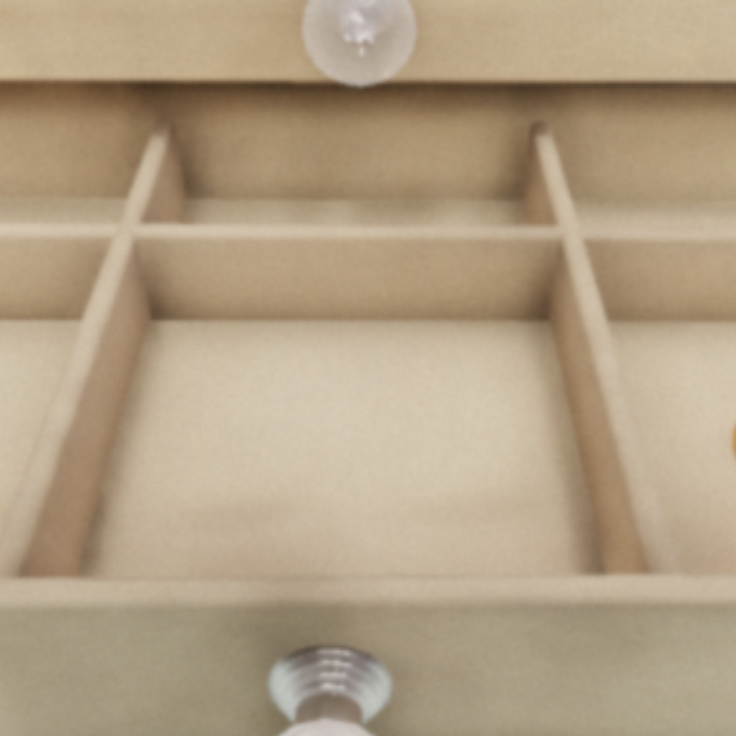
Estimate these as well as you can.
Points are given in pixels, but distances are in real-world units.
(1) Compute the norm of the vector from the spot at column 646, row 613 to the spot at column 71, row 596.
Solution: About 57 millimeters
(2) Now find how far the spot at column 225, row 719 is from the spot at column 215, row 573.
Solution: About 27 millimeters
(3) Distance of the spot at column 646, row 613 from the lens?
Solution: About 104 millimeters
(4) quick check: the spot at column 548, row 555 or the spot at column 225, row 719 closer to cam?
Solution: The spot at column 225, row 719
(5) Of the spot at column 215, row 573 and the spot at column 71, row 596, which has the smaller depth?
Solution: The spot at column 71, row 596
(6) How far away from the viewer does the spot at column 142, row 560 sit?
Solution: About 142 millimeters
